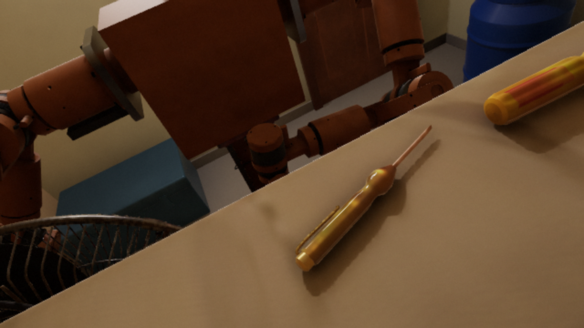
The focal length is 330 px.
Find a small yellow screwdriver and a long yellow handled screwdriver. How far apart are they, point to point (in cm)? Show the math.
Small yellow screwdriver: pixel (317, 245), depth ≈ 16.7 cm
Long yellow handled screwdriver: pixel (568, 72), depth ≈ 19.4 cm
Gap across the image ≈ 17.7 cm
Depth gap = 19.4 − 16.7 = 2.7 cm
Straight-line distance = √(gap across the image² + depth gap²) = √(17.7² + 2.7²) = 17.9 cm
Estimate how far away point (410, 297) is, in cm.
14.9
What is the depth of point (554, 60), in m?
0.231
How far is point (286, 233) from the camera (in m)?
0.190
